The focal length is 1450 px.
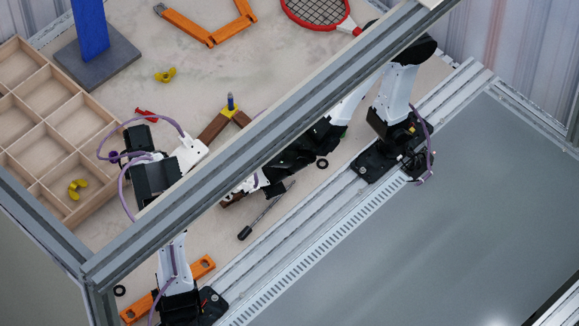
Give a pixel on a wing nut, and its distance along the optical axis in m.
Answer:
(172, 72), 3.202 m

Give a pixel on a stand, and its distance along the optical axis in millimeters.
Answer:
[88,60], 3221 millimeters

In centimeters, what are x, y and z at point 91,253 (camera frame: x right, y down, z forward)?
(-25.9, 11.8, 189.1)

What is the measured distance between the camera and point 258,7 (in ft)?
10.923

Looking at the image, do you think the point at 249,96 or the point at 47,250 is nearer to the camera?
the point at 47,250

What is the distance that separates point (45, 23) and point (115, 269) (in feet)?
5.177

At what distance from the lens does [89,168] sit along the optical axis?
3074mm

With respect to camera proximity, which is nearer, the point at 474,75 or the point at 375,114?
the point at 375,114

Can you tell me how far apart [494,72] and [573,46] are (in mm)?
306

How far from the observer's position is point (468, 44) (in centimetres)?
323.3

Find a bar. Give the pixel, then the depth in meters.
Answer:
[142, 305], 2.891 meters

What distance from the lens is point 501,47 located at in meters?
3.143

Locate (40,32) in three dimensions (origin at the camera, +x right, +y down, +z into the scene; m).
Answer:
(-0.569, -0.299, 3.306)

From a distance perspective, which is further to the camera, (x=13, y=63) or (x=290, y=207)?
(x=13, y=63)

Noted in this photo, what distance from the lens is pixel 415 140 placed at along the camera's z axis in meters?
3.116

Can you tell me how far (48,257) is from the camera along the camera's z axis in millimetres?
1888

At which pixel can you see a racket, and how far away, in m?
(344, 25), 3.279 m

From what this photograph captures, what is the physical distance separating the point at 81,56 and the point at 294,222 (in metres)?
0.625

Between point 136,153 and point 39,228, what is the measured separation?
0.844 meters

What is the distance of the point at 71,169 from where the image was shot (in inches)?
121.41

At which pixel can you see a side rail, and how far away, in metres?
(216, 122), 3.125 metres

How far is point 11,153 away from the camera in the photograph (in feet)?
10.106
